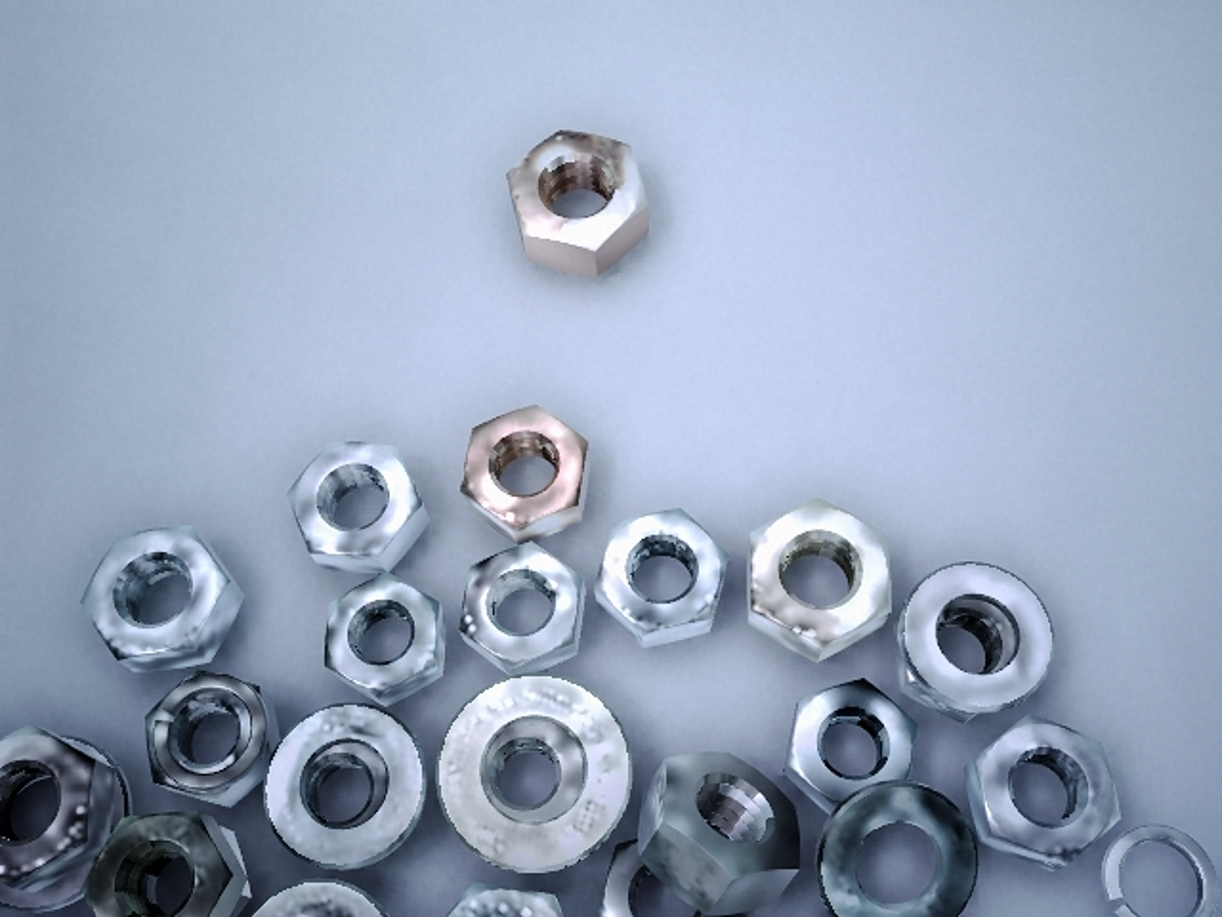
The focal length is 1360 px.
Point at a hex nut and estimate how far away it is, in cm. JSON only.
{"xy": [501, 511], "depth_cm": 15.2}
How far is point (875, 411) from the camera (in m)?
0.163
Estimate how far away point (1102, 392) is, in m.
0.163
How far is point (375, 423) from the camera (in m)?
0.165
